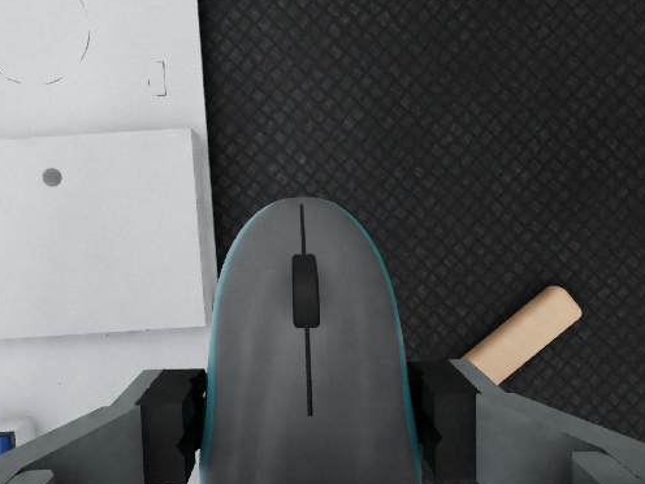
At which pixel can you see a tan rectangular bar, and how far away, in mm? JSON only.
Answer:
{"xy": [539, 320], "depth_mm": 194}

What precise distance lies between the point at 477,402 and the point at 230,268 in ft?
0.189

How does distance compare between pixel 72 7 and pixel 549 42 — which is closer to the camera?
pixel 72 7

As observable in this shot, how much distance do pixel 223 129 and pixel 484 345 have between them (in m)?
0.195

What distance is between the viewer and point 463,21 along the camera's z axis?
18.3 centimetres

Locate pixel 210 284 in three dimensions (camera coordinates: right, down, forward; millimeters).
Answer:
(-64, 23, 178)

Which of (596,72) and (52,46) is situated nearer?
(52,46)

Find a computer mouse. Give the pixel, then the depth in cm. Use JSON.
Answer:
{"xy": [336, 430], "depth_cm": 6.2}

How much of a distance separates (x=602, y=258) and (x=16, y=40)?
35.7cm

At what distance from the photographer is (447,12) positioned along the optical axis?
0.181 meters

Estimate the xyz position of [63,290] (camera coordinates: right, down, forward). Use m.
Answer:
(-0.136, 0.025, 0.158)

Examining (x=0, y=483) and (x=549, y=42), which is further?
(x=549, y=42)

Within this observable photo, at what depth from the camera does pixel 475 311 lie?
0.203 m

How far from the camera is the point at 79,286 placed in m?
0.159

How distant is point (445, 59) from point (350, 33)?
0.057 m

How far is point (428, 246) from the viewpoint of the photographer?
19.6cm

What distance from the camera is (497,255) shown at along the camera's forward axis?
20.0 centimetres

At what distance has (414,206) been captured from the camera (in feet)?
0.631

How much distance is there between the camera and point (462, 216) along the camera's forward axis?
196mm
